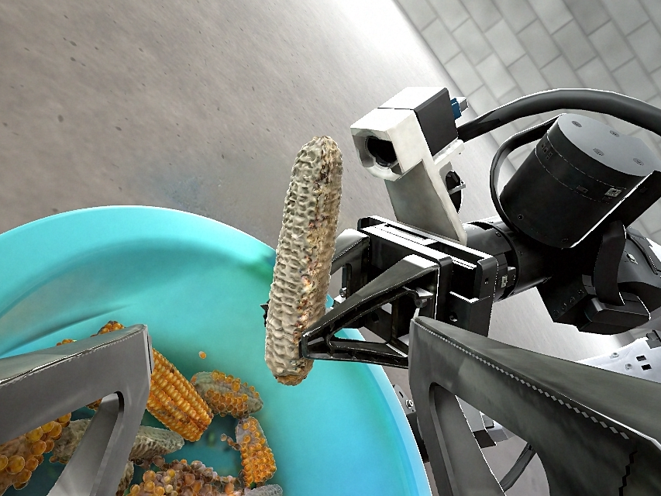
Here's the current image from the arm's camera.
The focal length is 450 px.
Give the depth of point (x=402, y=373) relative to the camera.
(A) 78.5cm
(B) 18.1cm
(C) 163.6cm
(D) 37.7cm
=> A
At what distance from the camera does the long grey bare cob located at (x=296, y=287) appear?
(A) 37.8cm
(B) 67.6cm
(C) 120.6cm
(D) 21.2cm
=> D
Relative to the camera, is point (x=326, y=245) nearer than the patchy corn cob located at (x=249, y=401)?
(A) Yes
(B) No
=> A
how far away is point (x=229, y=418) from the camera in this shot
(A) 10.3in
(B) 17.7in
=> B
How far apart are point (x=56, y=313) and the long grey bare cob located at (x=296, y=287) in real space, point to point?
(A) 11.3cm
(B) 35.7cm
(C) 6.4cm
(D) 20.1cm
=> D
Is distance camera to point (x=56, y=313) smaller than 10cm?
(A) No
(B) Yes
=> A
